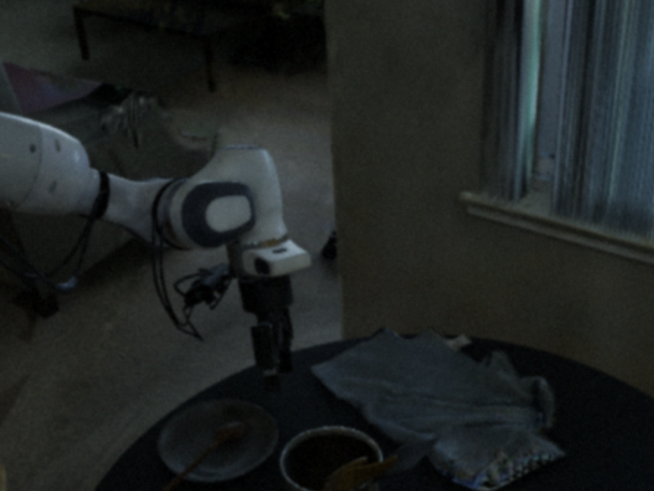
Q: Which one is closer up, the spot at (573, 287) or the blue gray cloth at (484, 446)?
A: The blue gray cloth at (484, 446)
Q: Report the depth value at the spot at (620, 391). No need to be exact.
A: About 1.8 metres
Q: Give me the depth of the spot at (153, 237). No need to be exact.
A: About 1.4 metres
